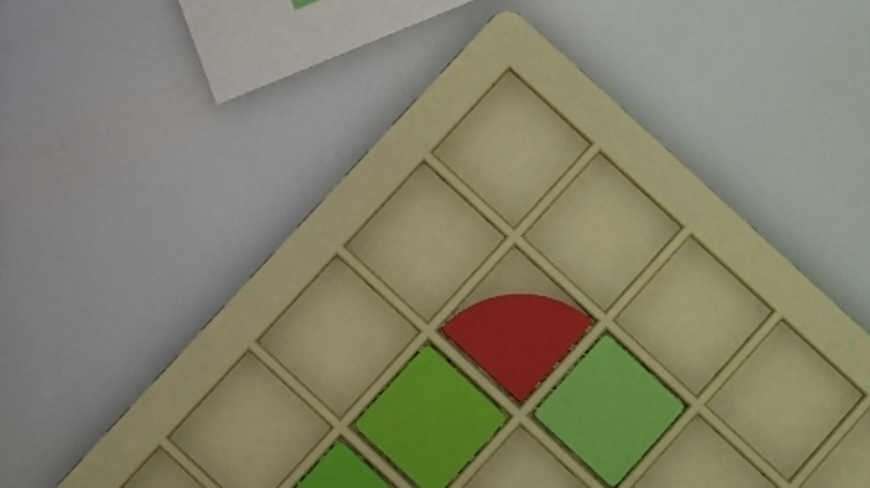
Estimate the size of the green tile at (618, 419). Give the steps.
Real span ≈ 2.5 cm
Endpoints: (567, 373), (649, 447)
Span in pixels = √((649 - 567)² + (447 - 373)²) = 110 px
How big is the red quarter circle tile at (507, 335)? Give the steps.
Real span ≈ 2.1 cm
Endpoints: (480, 366), (544, 296)
Span in pixels = √((544 - 480)² + (366 - 296)²) = 95 px
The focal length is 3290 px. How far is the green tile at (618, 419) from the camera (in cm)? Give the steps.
Distance = focal length · real span / span in pixels = 3290 · 2.5 / 110 = 74.8 cm
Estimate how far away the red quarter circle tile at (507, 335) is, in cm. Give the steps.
Distance = focal length · real span / span in pixels = 3290 · 2.1 / 95 = 72.7 cm
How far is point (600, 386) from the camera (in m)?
0.753
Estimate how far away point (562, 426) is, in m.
0.751
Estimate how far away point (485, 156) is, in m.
0.764
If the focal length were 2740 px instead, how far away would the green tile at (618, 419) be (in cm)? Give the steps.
Distance = focal length · real span / span in pixels = 2740 · 2.5 / 110 = 62.3 cm
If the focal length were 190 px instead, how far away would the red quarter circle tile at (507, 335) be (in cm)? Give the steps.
Distance = focal length · real span / span in pixels = 190 · 2.1 / 95 = 4.2 cm
